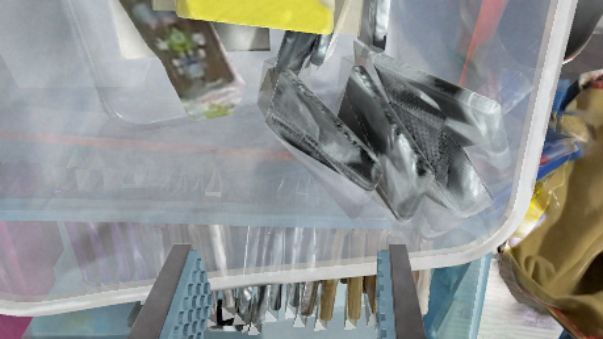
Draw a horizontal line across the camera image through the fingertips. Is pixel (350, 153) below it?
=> no
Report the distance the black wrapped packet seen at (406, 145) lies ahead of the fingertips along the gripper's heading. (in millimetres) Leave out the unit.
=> 56
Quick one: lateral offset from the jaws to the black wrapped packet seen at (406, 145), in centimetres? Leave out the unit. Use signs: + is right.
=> 3.7
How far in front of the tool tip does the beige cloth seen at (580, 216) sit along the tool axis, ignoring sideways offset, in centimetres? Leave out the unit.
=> 14.6
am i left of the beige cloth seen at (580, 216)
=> yes
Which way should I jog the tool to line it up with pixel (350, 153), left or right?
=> right
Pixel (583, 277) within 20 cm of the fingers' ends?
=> no
